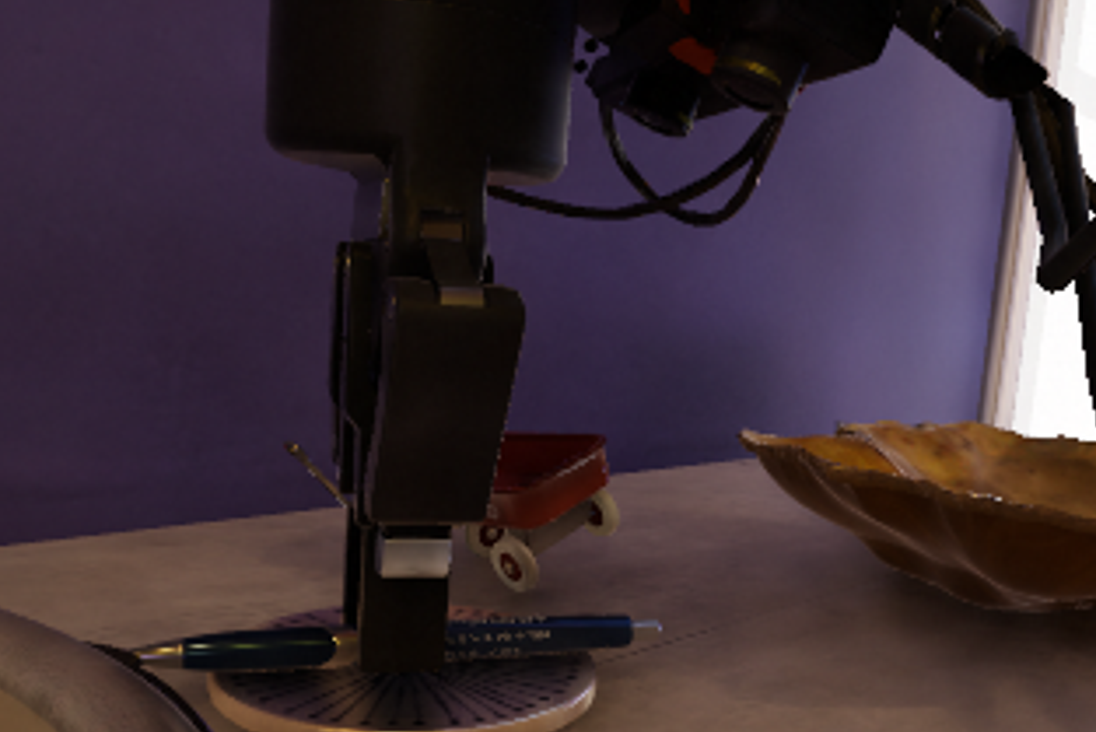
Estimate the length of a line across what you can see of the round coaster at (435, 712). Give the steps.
True size ≈ 8.9 cm
Edge pixels: (231, 720), (591, 699)
Apparent size = √((591 - 231)² + (720 - 699)²) = 361 px
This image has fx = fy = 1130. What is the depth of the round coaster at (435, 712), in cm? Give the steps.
Distance from the camera = focal length × true size / apparent size = 1130 × 8.9 / 361 = 27.9 cm
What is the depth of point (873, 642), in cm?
38.4
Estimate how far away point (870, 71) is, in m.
0.893
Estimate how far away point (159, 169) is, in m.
0.465
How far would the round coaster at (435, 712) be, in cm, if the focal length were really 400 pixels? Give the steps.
Distance from the camera = focal length × true size / apparent size = 400 × 8.9 / 361 = 9.9 cm
